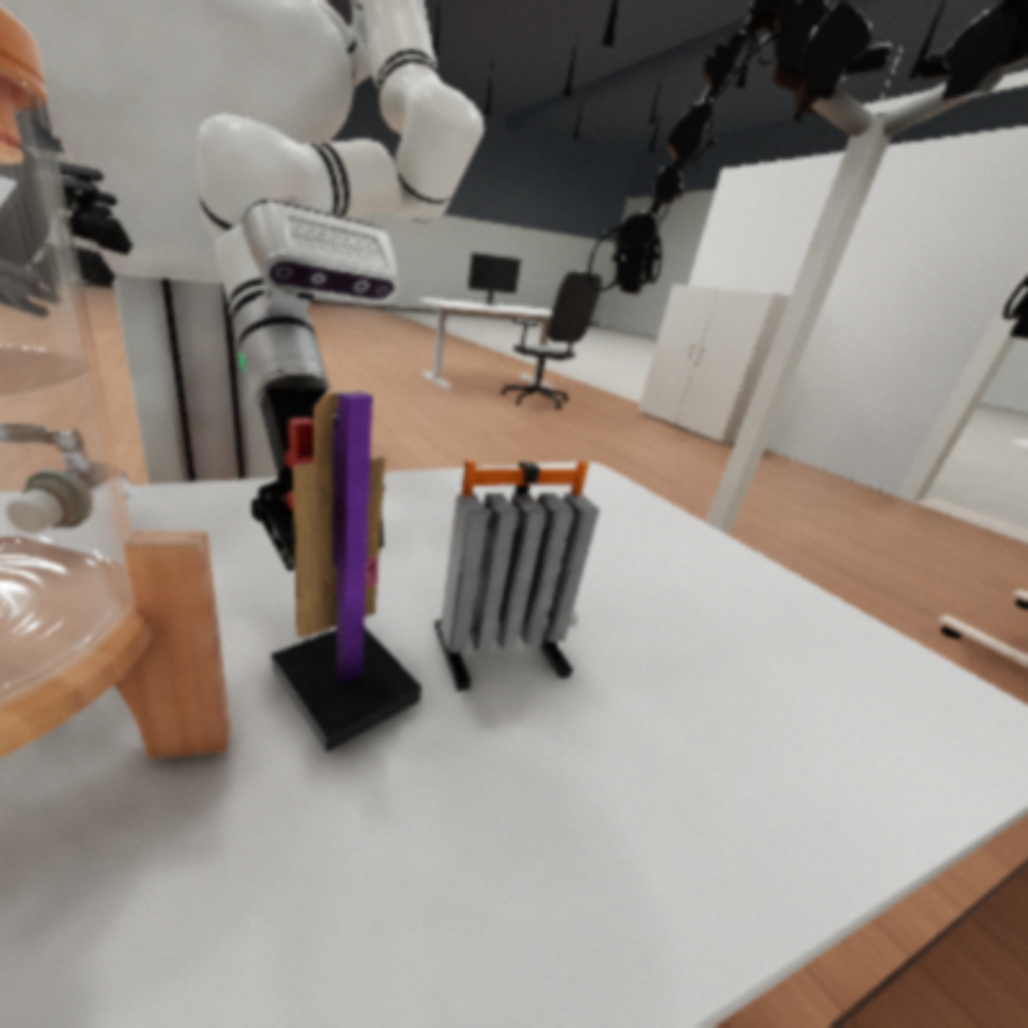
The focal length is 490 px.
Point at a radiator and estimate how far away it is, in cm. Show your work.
Pixel: (530, 587)
Opposite edges: (447, 563), (580, 585)
Size in the image = √((580 − 447)² + (585 − 563)²) = 135 px
Real size ≈ 9.9 cm
Depth = focal length × real size ÷ size in the image = 490 × 9.9 ÷ 135 = 35.9 cm
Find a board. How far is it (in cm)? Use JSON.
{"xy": [314, 530], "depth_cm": 28.2}
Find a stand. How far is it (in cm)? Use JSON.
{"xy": [358, 690], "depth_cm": 32.2}
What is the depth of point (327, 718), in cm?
29.9
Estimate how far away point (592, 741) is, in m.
0.32
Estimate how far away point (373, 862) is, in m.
0.24
